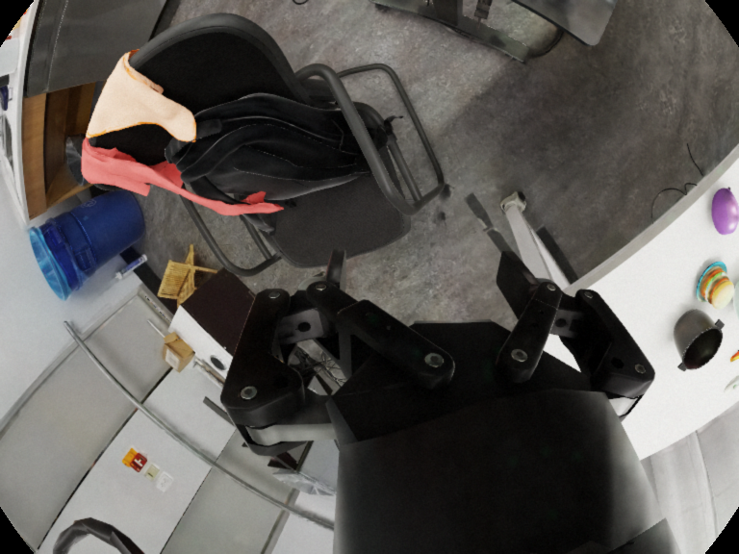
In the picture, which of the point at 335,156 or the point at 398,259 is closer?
the point at 335,156

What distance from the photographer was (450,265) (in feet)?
4.46

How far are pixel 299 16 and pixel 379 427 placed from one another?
4.781ft

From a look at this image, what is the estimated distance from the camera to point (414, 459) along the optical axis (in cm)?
4.3

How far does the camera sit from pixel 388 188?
0.57 metres

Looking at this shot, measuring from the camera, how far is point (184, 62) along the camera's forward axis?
30.4 centimetres

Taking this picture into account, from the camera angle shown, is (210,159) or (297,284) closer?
(210,159)

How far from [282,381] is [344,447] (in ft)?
0.09

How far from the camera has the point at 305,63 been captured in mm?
1034

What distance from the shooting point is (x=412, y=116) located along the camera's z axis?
40.78 inches

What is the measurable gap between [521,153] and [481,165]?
0.569ft

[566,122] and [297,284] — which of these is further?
[297,284]

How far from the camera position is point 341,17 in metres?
0.89

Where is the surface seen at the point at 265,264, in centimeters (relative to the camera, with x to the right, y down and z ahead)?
(-34.7, -4.3, 95.5)

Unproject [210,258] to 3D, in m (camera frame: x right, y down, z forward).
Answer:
(-1.049, -0.124, 1.783)

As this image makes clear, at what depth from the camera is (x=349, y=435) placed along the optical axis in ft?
0.21

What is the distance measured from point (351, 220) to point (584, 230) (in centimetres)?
102.1
